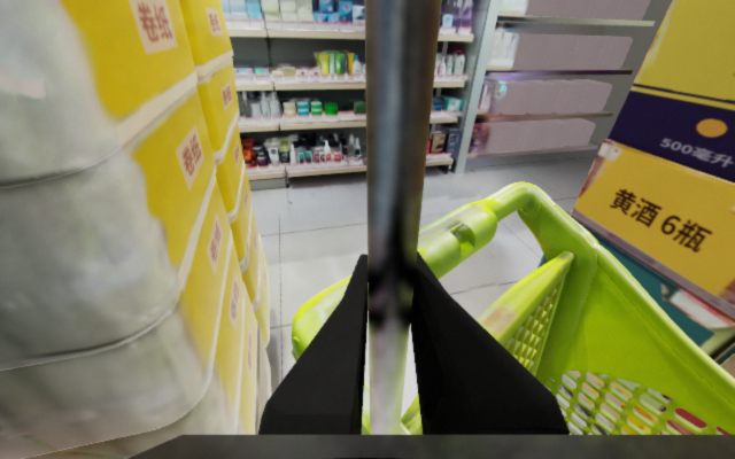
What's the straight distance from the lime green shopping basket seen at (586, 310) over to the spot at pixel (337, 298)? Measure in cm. 35.2 centimetres.
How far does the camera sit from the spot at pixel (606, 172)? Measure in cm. 71.7 centimetres.
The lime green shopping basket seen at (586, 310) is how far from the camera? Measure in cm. 39.4 centimetres.
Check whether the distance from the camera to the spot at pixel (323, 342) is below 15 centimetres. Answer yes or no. Yes.
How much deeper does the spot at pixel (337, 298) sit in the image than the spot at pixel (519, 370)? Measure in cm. 15.8 centimetres.
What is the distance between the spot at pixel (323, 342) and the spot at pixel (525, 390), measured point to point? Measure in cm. 4.9 centimetres.
